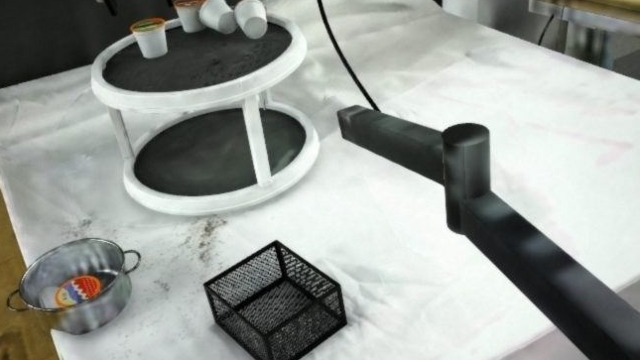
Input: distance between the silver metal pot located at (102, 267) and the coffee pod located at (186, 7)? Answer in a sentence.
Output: They're about 41.0 centimetres apart.
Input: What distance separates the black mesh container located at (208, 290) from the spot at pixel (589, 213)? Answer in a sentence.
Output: I'd say 46.8 centimetres.
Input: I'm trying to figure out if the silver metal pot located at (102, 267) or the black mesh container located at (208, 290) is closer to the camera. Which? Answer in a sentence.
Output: The black mesh container is closer to the camera.
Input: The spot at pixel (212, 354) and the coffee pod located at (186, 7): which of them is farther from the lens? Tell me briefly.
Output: Farther: the coffee pod located at (186, 7)
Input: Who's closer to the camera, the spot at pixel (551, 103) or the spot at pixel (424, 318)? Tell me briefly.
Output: The spot at pixel (424, 318), by the look of it.
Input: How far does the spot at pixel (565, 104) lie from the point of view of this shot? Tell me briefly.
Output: Looks like 101.9 centimetres.
